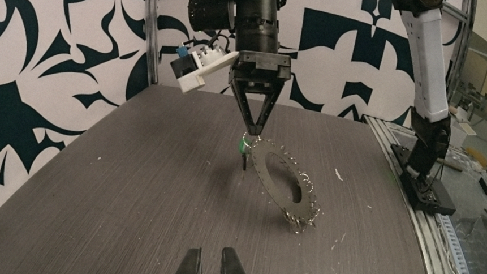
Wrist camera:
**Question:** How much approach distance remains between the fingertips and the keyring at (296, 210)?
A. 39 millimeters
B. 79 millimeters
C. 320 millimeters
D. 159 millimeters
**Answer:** D

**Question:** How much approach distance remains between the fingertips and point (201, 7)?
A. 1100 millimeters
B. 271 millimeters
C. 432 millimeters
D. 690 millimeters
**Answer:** B

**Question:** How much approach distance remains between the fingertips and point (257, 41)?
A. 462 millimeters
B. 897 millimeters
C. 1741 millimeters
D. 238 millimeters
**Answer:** D

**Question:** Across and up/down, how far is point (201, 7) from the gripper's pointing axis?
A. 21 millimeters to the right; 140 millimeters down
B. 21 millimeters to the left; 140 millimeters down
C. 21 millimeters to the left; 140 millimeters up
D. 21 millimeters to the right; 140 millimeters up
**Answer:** C

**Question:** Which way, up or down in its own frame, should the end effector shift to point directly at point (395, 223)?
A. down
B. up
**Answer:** A

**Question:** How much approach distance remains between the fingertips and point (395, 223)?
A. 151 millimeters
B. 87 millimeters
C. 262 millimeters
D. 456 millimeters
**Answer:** A

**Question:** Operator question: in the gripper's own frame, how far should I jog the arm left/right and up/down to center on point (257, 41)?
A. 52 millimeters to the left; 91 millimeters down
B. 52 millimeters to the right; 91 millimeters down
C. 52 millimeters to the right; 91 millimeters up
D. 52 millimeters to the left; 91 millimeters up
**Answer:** C

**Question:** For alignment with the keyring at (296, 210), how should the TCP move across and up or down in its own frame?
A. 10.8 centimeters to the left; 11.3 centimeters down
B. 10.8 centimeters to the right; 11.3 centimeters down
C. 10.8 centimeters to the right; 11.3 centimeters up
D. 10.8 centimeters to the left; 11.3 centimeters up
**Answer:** B

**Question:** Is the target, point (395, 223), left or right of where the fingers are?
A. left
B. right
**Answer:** B

